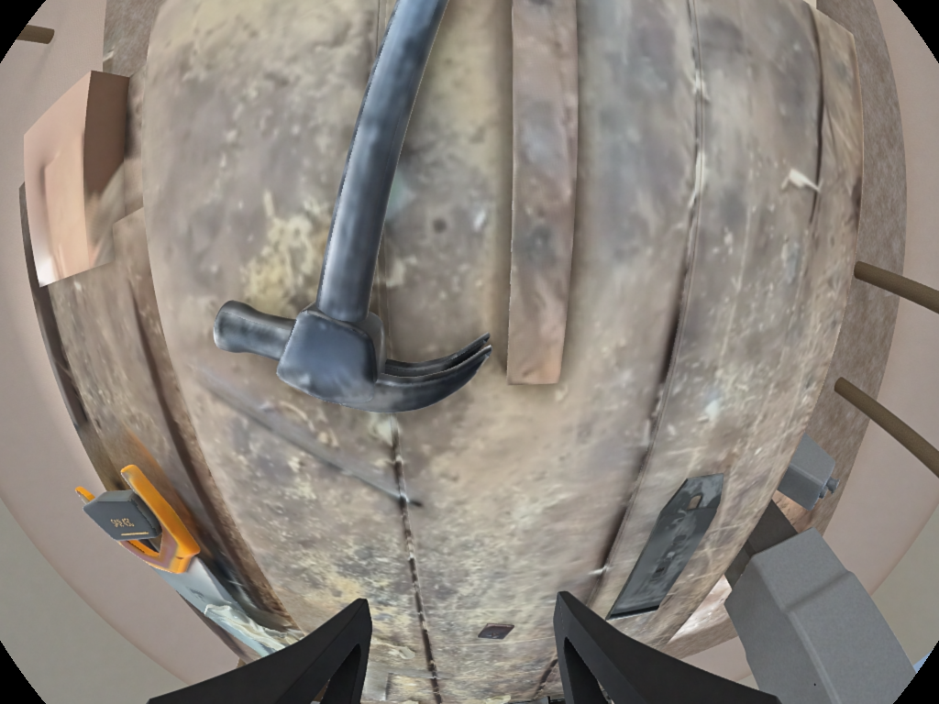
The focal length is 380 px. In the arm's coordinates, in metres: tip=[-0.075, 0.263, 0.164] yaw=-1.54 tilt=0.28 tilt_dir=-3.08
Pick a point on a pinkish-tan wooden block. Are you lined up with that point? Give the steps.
Pinkish-tan wooden block: at (71, 206)
Spot straight below the gripper: (463, 436)
Error right in the picture: about -0.250 m
Error up in the picture: about 0.143 m
Picture right, in the arm's axes = (cos(yaw), sin(yaw)) = (cos(-1.54), sin(-1.54)) = (0.031, -1.000)
Picture up, in the arm's axes = (-sin(yaw), cos(yaw)) = (1.000, 0.031)
Move = error right * picture right + error up * picture up = -0.250 * (0.031, -1.000) + 0.143 * (1.000, 0.031) = (0.135, 0.254) m
Goal = tip + move = (-0.075, 0.263) + (0.135, 0.254) = (0.060, 0.517) m
Distance to move = sqrt(0.135^2 + 0.254^2) = 0.288 m
Lined up (within 0.02 m)? 0.288 >= 0.02, so no
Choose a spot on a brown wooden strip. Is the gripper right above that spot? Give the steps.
Brown wooden strip: at (545, 266)
Spot straight below the gripper: (463, 436)
Error right in the picture: about 0.032 m
Error up in the picture: about 0.086 m
Picture right, in the arm's axes = (cos(yaw), sin(yaw)) = (cos(-1.54), sin(-1.54)) = (0.031, -1.000)
Picture up, in the arm's axes = (-sin(yaw), cos(yaw)) = (1.000, 0.031)
Move = error right * picture right + error up * picture up = 0.032 * (0.031, -1.000) + 0.086 * (1.000, 0.031) = (0.087, -0.029) m
Goal = tip + move = (-0.075, 0.263) + (0.087, -0.029) = (0.012, 0.234) m
Distance to move = sqrt(0.087^2 + (-0.029)^2) = 0.092 m
Lined up (within 0.02 m)? 0.092 >= 0.02, so no
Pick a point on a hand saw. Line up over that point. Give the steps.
Hand saw: at (138, 509)
Spot straight below the gripper: (463, 436)
Error right in the picture: about -0.260 m
Error up in the picture: about -0.084 m
Picture right, in the arm's axes = (cos(yaw), sin(yaw)) = (cos(-1.54), sin(-1.54)) = (0.031, -1.000)
Picture up, in the arm's axes = (-sin(yaw), cos(yaw)) = (1.000, 0.031)
Move = error right * picture right + error up * picture up = -0.260 * (0.031, -1.000) + (-0.084) * (1.000, 0.031) = (-0.092, 0.257) m
Goal = tip + move = (-0.075, 0.263) + (-0.092, 0.257) = (-0.167, 0.520) m
Distance to move = sqrt((-0.092)^2 + 0.257^2) = 0.273 m
Lined up before the move (within 0.02 m)? 0.273 >= 0.02, so no
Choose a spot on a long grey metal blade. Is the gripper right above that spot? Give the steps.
Long grey metal blade: at (639, 593)
Spot straight below the gripper: (463, 436)
Error right in the picture: about 0.145 m
Error up in the picture: about -0.171 m
Picture right, in the arm's axes = (cos(yaw), sin(yaw)) = (cos(-1.54), sin(-1.54)) = (0.031, -1.000)
Picture up, in the arm's axes = (-sin(yaw), cos(yaw)) = (1.000, 0.031)
Move = error right * picture right + error up * picture up = 0.145 * (0.031, -1.000) + (-0.171) * (1.000, 0.031) = (-0.167, -0.150) m
Goal = tip + move = (-0.075, 0.263) + (-0.167, -0.150) = (-0.242, 0.113) m
Distance to move = sqrt((-0.167)^2 + (-0.150)^2) = 0.224 m
Lined up (within 0.02 m)? 0.224 >= 0.02, so no
